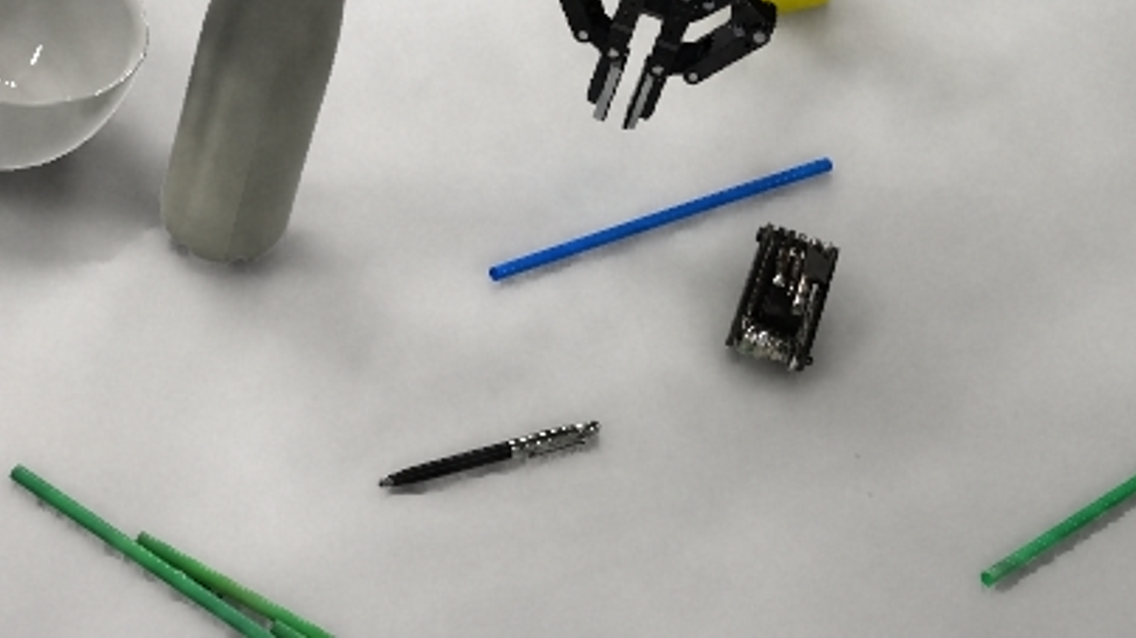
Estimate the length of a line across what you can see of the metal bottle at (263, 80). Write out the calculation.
Physical size ≈ 6.7 cm
Edges: (194, 63), (322, 95)
Apparent size = √((322 − 194)² + (95 − 63)²) = 132 px
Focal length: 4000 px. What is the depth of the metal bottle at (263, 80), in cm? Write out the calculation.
Depth = focal length × physical size ÷ apparent size = 4000 × 6.7 ÷ 132 = 203.0 cm
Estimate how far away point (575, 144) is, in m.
2.238
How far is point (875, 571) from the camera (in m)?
2.042
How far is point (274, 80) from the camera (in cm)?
199.6
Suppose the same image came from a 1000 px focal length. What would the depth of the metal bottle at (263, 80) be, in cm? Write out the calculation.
Depth = focal length × physical size ÷ apparent size = 1000 × 6.7 ÷ 132 = 50.8 cm
